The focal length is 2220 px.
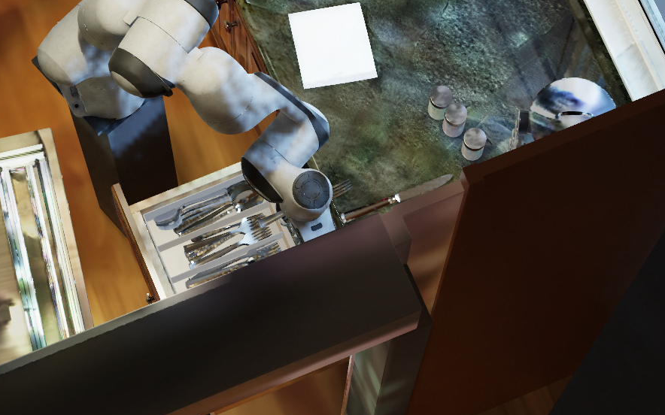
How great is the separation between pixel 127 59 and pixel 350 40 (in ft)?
2.660

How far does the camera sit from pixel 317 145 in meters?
4.039

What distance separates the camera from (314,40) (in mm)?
4412

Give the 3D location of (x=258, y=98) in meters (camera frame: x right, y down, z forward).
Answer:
(-0.128, -0.189, 3.829)

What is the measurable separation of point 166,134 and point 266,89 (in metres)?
0.825

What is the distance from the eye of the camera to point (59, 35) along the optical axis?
3993 millimetres

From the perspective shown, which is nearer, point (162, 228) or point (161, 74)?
point (161, 74)

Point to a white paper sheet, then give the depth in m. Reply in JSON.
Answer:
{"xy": [338, 51], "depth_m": 4.407}

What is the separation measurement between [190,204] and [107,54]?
52.0 cm

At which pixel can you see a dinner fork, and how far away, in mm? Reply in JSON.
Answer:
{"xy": [219, 267], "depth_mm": 4422}

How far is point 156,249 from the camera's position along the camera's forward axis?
4445mm

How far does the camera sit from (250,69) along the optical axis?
4.918 m

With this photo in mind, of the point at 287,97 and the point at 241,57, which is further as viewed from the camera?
the point at 241,57

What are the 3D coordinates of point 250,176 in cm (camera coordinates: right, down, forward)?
(-14.9, -5.6, 401.2)

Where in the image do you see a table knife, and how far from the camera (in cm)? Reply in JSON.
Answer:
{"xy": [354, 213], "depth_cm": 431.2}

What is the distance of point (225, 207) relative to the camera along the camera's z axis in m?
4.450

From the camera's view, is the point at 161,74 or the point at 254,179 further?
the point at 254,179

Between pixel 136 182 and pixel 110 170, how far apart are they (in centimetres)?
11.0

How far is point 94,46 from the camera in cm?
391.5

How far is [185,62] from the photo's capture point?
3733mm
